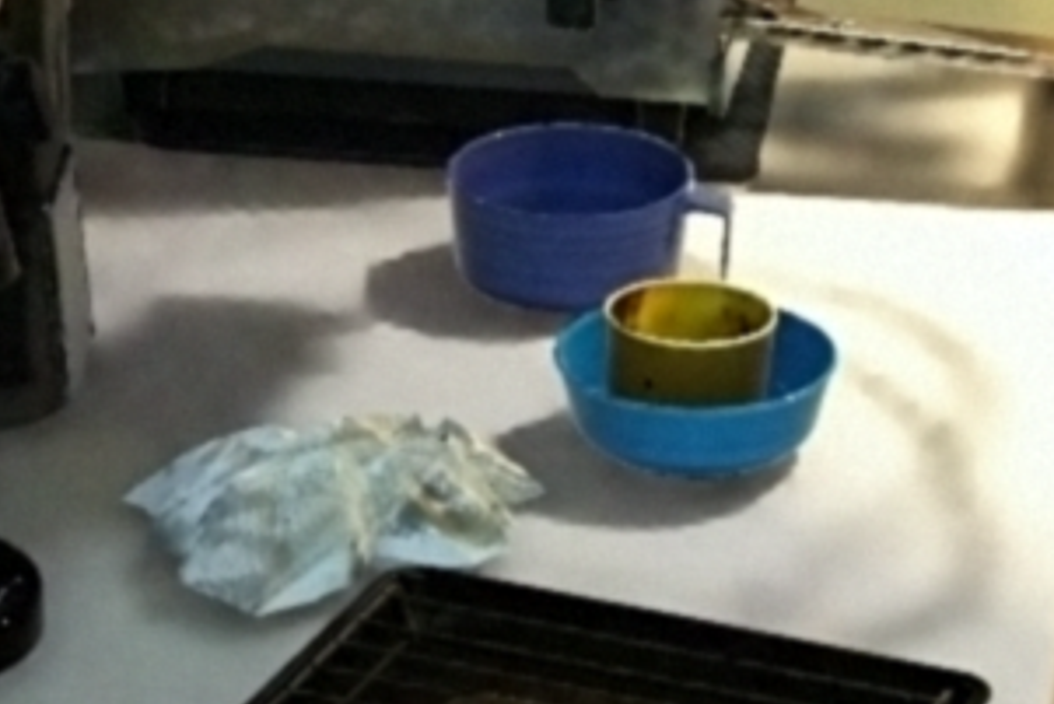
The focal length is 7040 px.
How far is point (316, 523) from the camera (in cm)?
277.0
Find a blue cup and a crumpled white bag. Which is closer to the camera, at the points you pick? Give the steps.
Blue cup: pixel (551, 211), depth ≈ 313.1 cm
Crumpled white bag: pixel (393, 495), depth ≈ 280.4 cm
Depths: 280.4 < 313.1
Closer to the camera: crumpled white bag
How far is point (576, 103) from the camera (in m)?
3.27
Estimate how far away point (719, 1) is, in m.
3.18
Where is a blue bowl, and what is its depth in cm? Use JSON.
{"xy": [632, 443], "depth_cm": 288.1}
